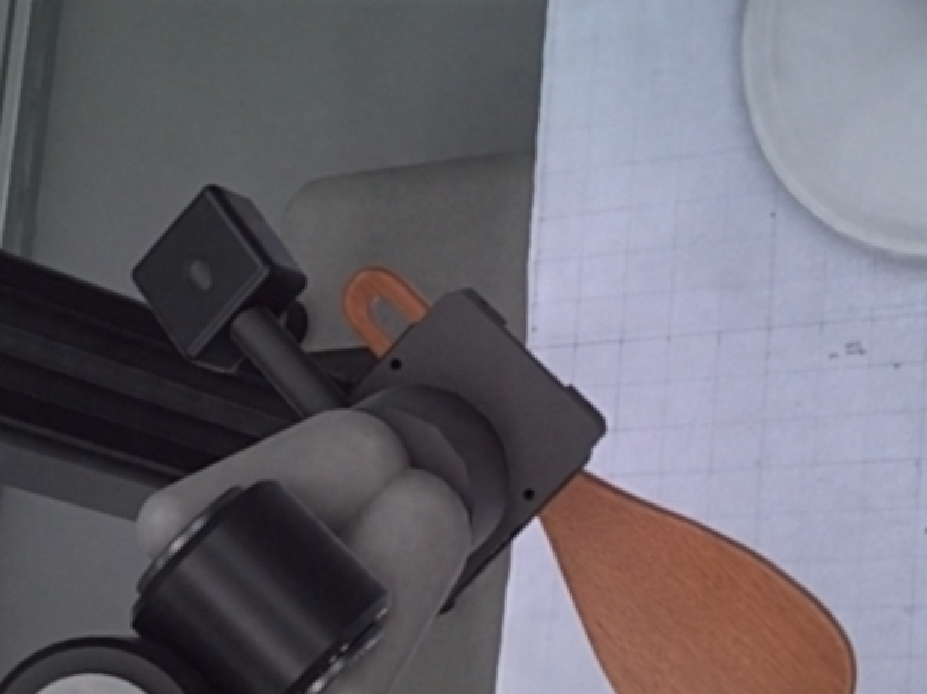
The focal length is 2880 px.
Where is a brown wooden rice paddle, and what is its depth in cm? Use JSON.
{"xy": [702, 691], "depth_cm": 97.3}
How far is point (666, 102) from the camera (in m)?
1.23
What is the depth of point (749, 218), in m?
1.19
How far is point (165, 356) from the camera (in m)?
1.62
